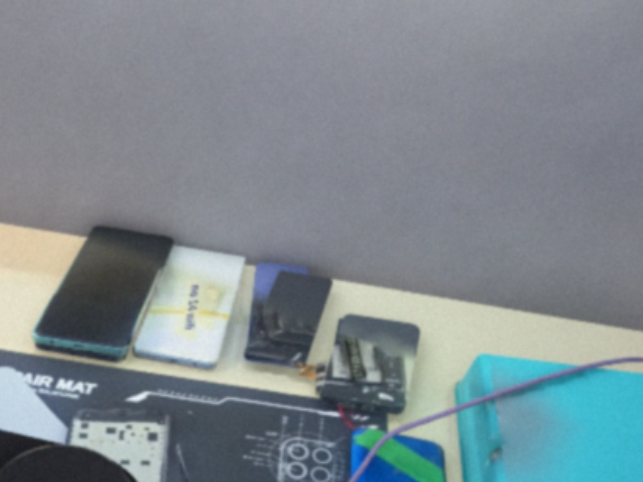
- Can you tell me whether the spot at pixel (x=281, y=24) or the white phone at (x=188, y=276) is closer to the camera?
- the spot at pixel (x=281, y=24)
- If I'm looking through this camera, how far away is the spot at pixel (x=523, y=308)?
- 33.0 in
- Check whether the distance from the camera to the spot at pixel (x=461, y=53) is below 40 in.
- yes
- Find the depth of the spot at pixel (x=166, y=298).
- 29.8 in
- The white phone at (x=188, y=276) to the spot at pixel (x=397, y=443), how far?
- 10.3 in
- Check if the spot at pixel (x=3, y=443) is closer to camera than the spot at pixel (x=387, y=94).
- yes
